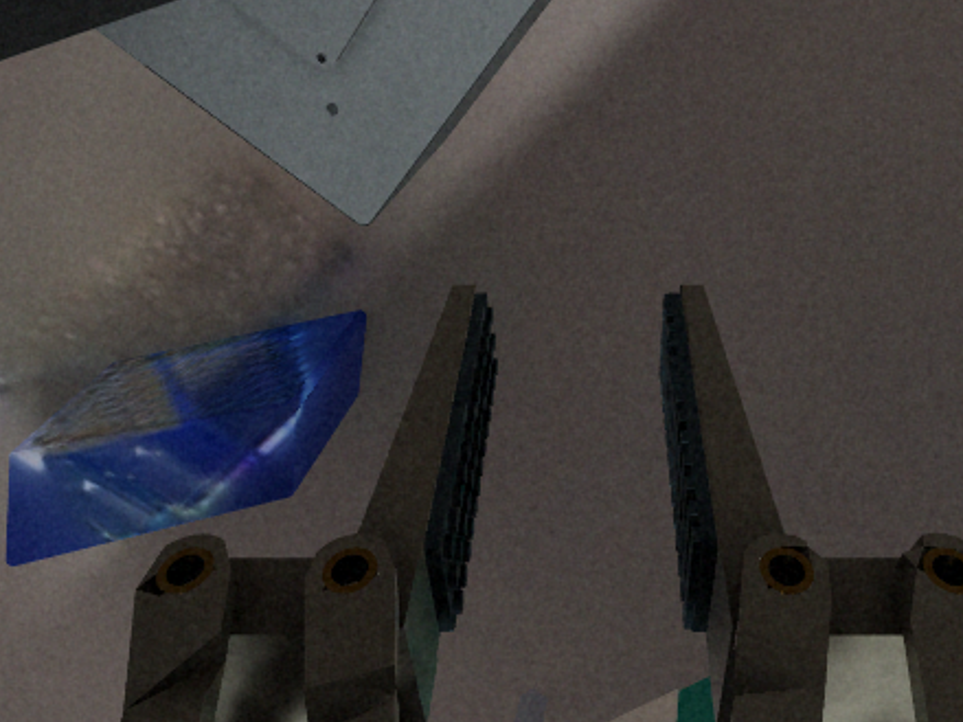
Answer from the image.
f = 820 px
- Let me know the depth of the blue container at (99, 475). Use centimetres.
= 117.6
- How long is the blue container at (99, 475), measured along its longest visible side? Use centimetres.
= 51.6
